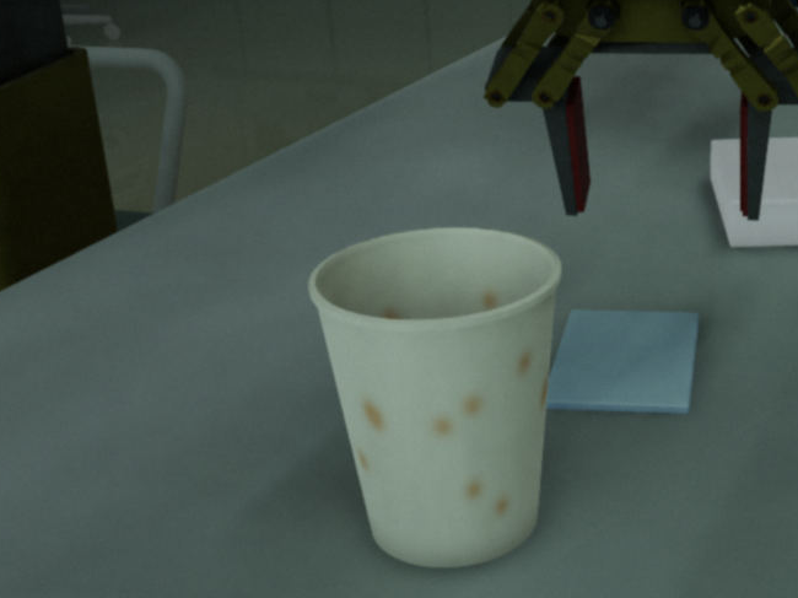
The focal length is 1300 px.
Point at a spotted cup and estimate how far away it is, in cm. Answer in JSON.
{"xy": [422, 396], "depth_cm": 36.9}
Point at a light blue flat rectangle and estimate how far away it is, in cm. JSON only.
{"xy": [598, 348], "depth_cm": 53.0}
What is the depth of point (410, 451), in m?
0.379
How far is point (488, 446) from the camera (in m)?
0.382
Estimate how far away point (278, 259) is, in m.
0.644
